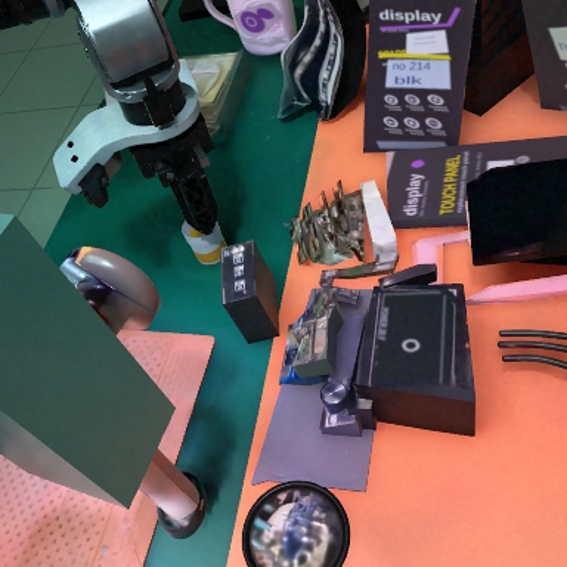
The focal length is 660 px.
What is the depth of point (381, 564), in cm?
41.1
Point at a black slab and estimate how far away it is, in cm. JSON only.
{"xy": [523, 211], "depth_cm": 47.4}
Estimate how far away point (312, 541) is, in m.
0.431
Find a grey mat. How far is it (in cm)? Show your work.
Pixel: (281, 452)
Opposite edges: (311, 481), (317, 384)
Size in pixels = √((317 - 311)² + (481 - 384)²) = 97 px
Actual size ≈ 7.4 cm
Depth = focal length × actual size / size in pixels = 660 × 7.4 / 97 = 50.4 cm
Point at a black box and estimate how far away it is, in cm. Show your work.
Pixel: (377, 374)
Opposite edges: (397, 271), (397, 424)
Size in pixels = 424 - 271 = 153 px
Actual size ≈ 10.8 cm
Depth = focal length × actual size / size in pixels = 660 × 10.8 / 153 = 46.6 cm
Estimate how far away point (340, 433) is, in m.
0.465
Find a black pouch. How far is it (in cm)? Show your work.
Pixel: (316, 80)
Opposite edges: (280, 58), (364, 62)
Size in pixels = √((364 - 280)² + (62 - 58)²) = 84 px
Actual size ≈ 8.6 cm
Depth = focal length × actual size / size in pixels = 660 × 8.6 / 84 = 67.6 cm
